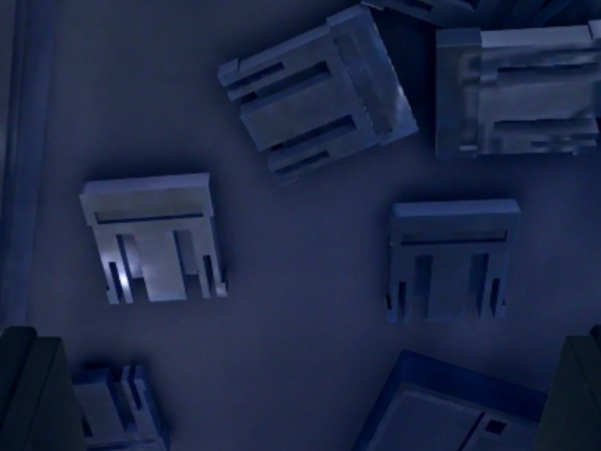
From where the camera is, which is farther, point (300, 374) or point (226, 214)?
point (300, 374)

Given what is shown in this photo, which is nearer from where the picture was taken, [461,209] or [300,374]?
[461,209]

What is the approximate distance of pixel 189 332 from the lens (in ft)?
0.427

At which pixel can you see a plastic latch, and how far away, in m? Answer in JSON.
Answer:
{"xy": [447, 268], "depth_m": 0.117}

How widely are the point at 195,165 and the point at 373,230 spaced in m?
0.029

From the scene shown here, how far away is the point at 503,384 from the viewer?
0.132m

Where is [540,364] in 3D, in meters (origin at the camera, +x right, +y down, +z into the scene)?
(0.042, 0.024, 0.136)

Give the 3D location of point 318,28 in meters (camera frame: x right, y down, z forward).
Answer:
(0.002, -0.025, 0.097)

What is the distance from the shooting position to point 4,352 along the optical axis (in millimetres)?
89

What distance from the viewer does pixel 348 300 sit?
0.415 feet

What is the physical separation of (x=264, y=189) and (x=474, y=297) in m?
0.040

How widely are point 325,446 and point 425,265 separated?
0.048 m

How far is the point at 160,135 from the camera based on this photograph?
0.108 m

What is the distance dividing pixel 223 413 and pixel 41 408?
61 millimetres

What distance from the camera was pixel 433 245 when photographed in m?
0.115

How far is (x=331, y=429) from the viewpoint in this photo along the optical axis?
0.477ft

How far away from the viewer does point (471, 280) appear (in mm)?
122

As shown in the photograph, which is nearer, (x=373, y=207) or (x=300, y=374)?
(x=373, y=207)
